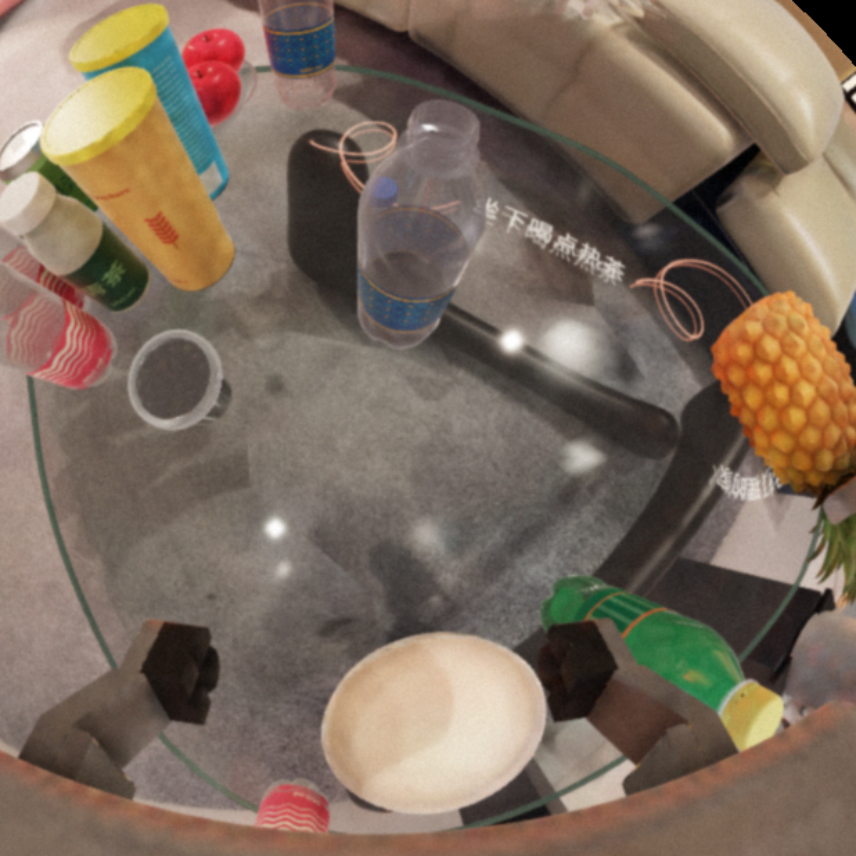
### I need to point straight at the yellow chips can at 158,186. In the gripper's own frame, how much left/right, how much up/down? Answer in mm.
left by 129 mm, then up by 143 mm

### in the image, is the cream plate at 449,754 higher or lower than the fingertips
lower

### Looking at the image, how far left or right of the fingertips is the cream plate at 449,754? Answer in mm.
right by 69 mm

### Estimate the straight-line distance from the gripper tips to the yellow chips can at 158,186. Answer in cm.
around 26.6 cm

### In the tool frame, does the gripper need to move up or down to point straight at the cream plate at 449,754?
down

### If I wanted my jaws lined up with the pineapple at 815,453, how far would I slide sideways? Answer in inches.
right by 10.6 in

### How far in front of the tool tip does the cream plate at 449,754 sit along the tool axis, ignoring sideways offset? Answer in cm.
around 12.4 cm

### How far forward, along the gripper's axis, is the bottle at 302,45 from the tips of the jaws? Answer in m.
around 0.312 m

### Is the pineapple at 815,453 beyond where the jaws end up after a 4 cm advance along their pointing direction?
yes

